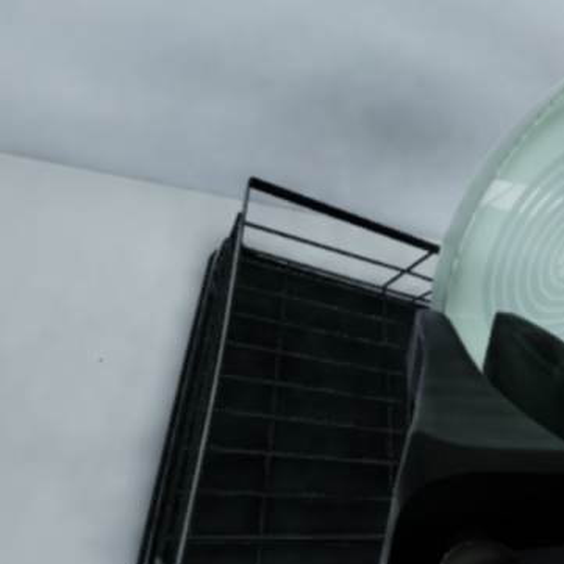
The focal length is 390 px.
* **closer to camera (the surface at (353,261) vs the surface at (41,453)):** The surface at (41,453)
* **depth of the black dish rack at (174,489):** 29.0 cm
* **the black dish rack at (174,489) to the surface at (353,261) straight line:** 30.7 cm
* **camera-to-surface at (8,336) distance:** 32.6 cm
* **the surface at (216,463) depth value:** 32.6 cm
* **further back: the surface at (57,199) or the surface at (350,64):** The surface at (57,199)
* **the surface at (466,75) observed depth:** 30.7 cm
